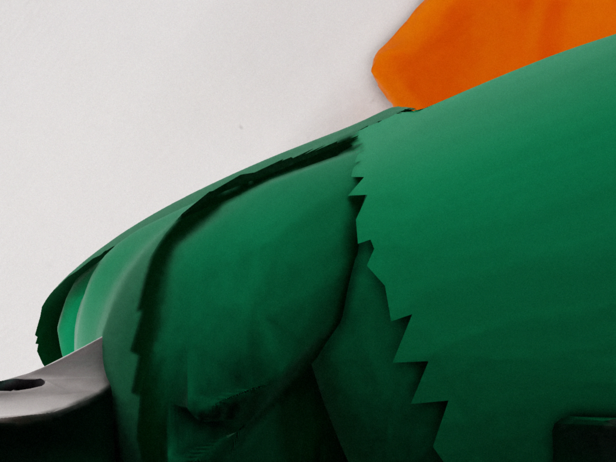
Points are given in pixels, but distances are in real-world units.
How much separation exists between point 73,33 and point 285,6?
0.398 feet

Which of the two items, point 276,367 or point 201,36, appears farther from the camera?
point 201,36

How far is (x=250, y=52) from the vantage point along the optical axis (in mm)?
349

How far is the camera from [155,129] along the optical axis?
35.8cm

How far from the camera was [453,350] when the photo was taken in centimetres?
6.0

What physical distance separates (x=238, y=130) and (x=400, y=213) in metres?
0.295

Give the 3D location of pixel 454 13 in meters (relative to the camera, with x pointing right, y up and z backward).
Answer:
(0.075, 0.111, -0.318)

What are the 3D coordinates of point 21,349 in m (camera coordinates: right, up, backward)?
(-0.173, -0.072, -0.377)

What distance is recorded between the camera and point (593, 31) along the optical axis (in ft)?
1.021

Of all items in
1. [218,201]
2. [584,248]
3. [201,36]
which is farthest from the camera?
[201,36]

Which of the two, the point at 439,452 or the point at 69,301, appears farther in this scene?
the point at 69,301

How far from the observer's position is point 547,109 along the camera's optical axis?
0.229 ft

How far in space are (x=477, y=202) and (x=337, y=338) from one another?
0.079 ft

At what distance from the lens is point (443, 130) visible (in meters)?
0.087

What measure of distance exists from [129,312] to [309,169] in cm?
3.5

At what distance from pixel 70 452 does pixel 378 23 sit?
31.8cm

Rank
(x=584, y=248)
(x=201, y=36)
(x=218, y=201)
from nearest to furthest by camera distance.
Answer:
(x=584, y=248) → (x=218, y=201) → (x=201, y=36)

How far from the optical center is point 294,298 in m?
0.064

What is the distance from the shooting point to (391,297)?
0.065 m

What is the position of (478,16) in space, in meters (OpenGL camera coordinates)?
(0.086, 0.108, -0.314)

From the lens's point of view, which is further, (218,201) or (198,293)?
(218,201)

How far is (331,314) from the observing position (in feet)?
0.235
